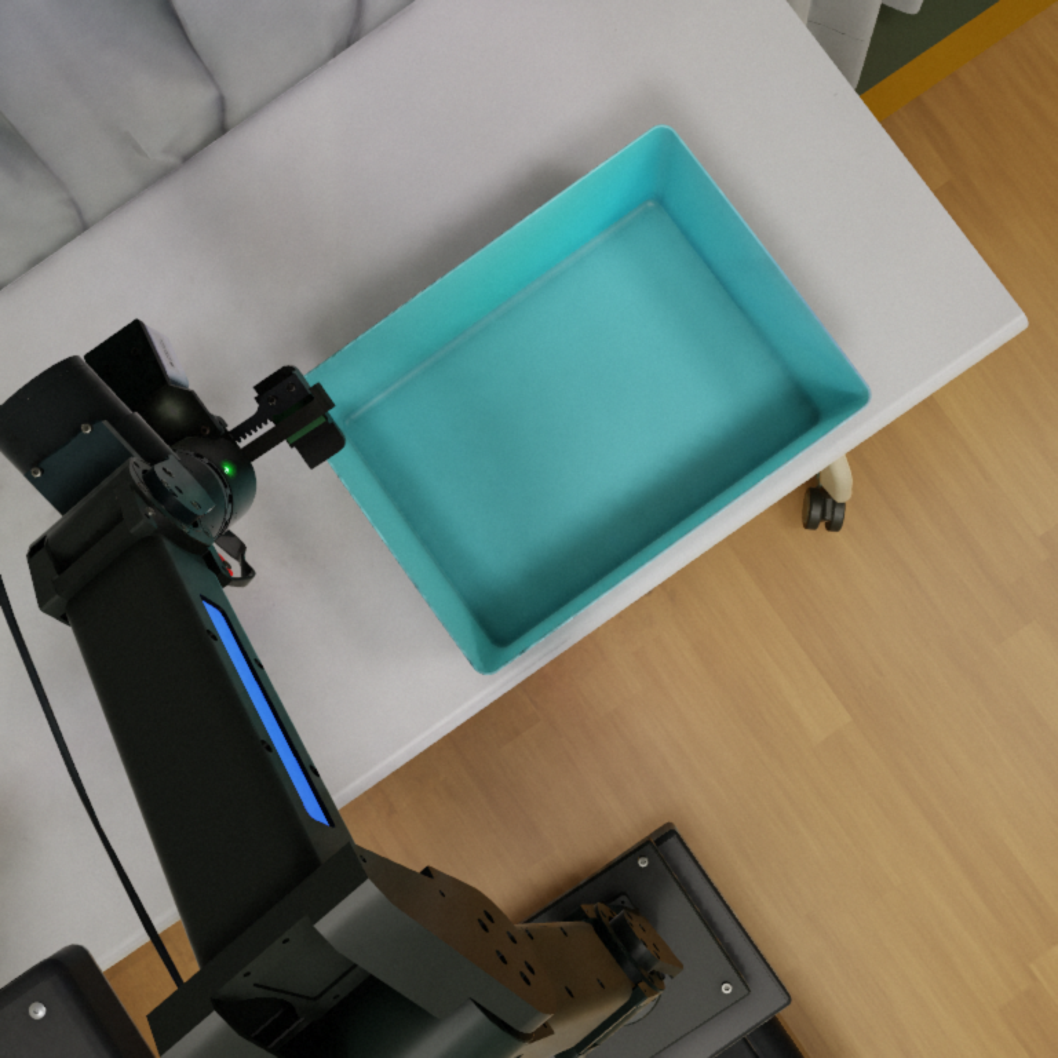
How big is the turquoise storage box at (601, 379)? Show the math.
Physical size ≈ 34.6 cm
Edges: (380, 538), (772, 257)
Apparent size = √((772 − 380)² + (538 − 257)²) = 482 px
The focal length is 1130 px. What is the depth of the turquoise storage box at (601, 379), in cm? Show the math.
Depth = focal length × physical size ÷ apparent size = 1130 × 34.6 ÷ 482 = 81.1 cm
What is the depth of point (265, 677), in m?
0.457
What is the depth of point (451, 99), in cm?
91.3
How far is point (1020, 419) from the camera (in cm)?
159.5
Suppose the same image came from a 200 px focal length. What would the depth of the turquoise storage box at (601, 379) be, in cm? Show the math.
Depth = focal length × physical size ÷ apparent size = 200 × 34.6 ÷ 482 = 14.4 cm
